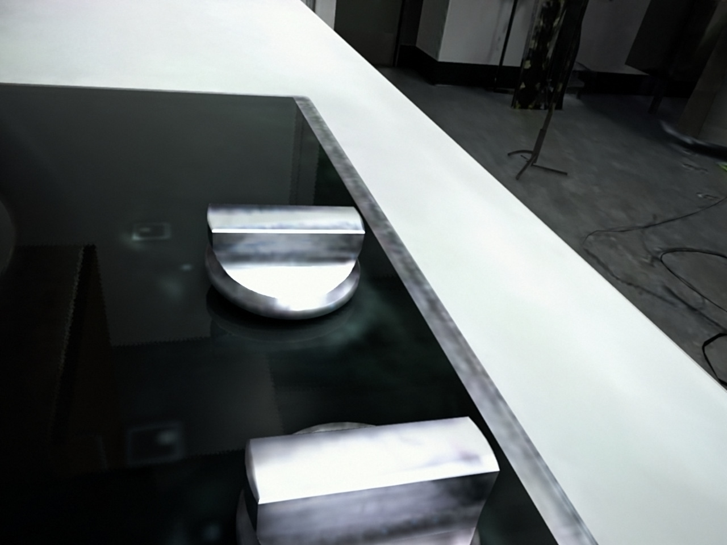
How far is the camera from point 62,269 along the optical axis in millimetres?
148

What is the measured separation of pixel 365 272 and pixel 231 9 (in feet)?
1.404

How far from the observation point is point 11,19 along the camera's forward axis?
14.76 inches

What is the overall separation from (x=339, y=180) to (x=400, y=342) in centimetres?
9.3

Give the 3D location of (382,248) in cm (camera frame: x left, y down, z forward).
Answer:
(-0.6, -0.7, 17.8)

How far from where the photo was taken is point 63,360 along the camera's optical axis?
122mm

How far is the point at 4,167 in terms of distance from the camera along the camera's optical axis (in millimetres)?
190

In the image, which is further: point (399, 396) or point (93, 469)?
point (399, 396)

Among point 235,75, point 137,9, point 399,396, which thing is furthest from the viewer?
point 137,9

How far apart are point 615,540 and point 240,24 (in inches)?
17.90

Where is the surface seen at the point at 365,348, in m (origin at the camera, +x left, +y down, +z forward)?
(0.000, 0.018, 0.138)

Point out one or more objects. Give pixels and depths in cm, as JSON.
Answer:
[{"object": "stove knob", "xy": [303, 264], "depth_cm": 14.6}]

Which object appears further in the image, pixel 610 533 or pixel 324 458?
pixel 610 533

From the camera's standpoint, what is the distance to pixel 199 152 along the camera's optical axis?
220 millimetres

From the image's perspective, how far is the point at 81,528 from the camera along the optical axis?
0.092 meters

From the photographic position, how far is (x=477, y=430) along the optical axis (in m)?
0.095

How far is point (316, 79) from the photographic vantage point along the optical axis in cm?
35.4

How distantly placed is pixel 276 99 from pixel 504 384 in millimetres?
201
